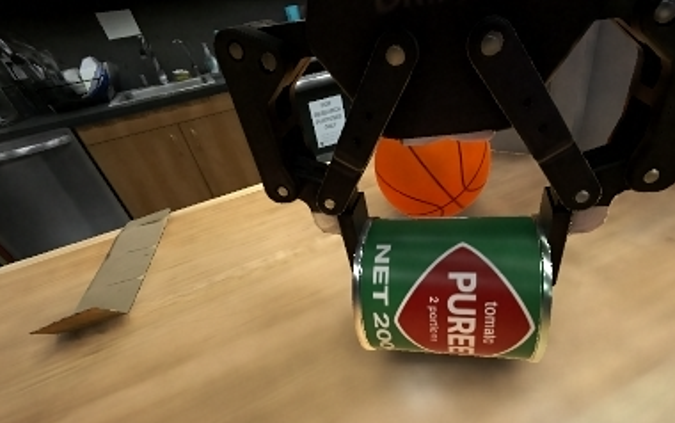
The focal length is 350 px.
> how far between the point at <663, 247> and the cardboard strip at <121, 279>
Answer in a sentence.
That's roughly 391 mm.
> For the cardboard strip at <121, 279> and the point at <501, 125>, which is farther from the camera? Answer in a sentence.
The cardboard strip at <121, 279> is the more distant one.
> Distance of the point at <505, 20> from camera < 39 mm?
nope
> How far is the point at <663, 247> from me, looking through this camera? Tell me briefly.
Somewhere near 195 mm.
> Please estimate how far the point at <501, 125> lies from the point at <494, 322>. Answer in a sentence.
That's roughly 70 mm.
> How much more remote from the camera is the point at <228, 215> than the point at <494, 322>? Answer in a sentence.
The gap is 240 mm.
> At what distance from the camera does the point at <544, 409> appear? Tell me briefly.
About 130 mm.
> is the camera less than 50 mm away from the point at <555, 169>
nope
